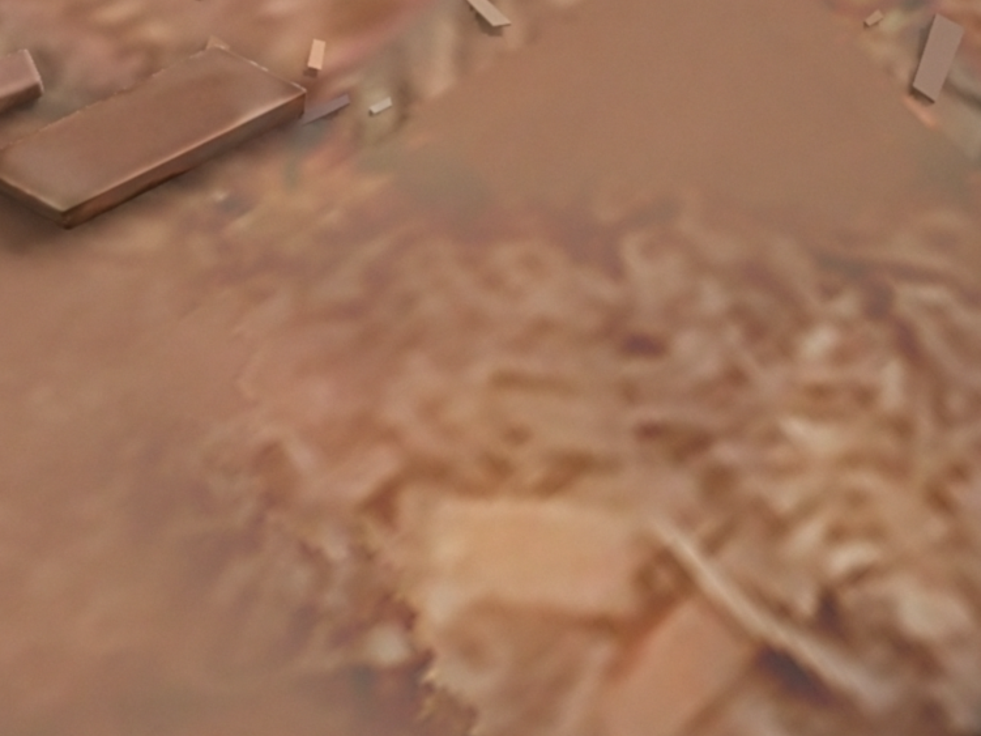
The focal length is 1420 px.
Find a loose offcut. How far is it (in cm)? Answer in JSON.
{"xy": [178, 127], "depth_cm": 22.7}
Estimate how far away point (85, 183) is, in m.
0.22
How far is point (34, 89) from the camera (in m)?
0.23
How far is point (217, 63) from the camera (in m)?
0.23
